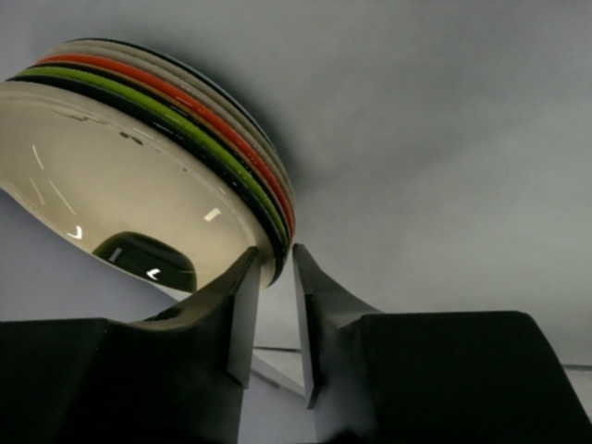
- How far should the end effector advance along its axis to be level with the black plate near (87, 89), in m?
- The black plate near (87, 89) is 0.015 m ahead.
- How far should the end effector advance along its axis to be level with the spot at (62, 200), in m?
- The spot at (62, 200) is 0.043 m ahead.
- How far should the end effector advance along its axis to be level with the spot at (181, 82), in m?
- The spot at (181, 82) is 0.029 m ahead.
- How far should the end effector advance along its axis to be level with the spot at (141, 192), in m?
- The spot at (141, 192) is 0.028 m ahead.
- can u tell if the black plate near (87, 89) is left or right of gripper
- The answer is left.
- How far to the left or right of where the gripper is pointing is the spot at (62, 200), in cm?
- I'd say 12.7 cm left.
